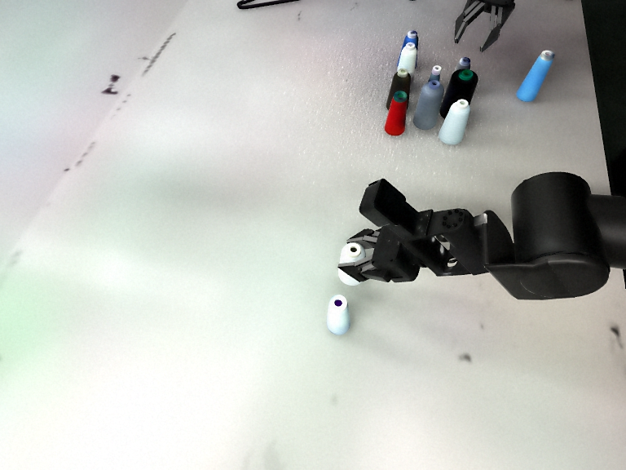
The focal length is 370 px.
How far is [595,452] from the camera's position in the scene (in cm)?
55.7

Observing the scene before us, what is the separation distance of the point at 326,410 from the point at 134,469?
1.032ft

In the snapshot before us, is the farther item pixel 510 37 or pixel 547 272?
pixel 510 37

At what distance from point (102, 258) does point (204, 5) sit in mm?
917

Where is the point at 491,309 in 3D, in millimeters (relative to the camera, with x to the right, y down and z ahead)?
(323, 135, 671)

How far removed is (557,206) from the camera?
0.374 m

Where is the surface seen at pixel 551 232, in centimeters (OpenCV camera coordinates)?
(23.3, -0.2, 36.0)

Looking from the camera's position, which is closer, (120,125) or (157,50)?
(120,125)

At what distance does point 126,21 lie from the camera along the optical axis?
119.2cm

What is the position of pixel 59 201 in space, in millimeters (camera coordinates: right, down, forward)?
(-584, -78, 852)

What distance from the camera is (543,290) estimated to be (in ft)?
1.262

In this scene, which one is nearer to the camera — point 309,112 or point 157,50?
point 309,112

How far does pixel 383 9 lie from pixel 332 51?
0.827ft

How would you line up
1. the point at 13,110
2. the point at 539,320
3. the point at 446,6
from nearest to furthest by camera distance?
1. the point at 539,320
2. the point at 13,110
3. the point at 446,6

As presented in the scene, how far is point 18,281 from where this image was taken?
0.758m

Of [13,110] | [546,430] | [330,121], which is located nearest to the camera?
[546,430]

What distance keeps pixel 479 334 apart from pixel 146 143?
2.830ft

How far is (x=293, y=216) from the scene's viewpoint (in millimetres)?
793

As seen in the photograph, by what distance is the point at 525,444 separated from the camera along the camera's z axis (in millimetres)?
567

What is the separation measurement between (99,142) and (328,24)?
0.737m

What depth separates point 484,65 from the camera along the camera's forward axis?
0.988 metres

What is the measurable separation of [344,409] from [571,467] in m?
0.344

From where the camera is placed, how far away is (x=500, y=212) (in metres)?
0.767
